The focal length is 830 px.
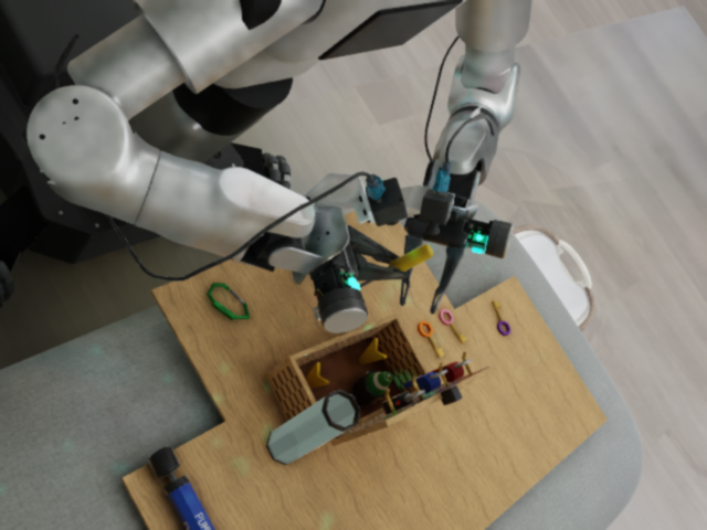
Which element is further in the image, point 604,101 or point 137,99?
point 604,101

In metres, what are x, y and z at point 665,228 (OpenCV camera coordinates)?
(0.852, -0.101, 2.267)

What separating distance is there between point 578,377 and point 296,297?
18.35 inches

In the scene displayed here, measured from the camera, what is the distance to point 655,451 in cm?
183.7

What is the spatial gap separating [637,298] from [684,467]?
42.0 cm

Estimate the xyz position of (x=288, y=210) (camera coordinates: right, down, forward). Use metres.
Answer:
(-0.055, -0.046, 0.701)

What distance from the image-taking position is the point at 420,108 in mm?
1944

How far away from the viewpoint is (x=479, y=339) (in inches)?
45.33

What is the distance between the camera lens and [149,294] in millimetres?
1360

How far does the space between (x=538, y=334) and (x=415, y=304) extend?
21.8 centimetres

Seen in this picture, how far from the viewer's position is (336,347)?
978 mm

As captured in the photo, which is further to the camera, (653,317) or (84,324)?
(653,317)

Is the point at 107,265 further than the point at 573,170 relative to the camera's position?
No

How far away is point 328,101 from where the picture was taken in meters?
1.792

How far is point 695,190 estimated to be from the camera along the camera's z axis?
2444 millimetres

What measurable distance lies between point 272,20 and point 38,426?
46.3cm

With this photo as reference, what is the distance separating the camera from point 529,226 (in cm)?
173.0

